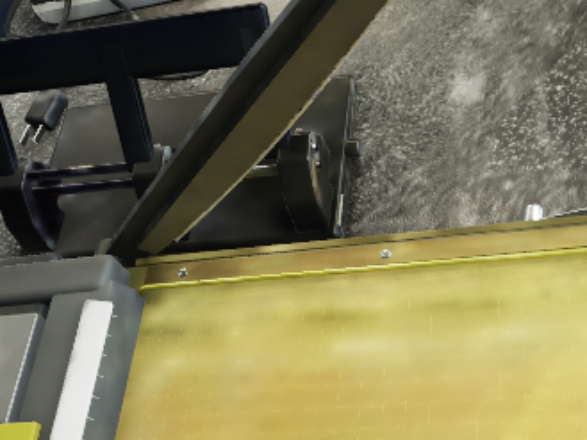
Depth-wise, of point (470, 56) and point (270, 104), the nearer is point (270, 104).
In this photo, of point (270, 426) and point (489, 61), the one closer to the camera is point (270, 426).
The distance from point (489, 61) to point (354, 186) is 14 cm.
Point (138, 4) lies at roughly 79 cm from the camera.
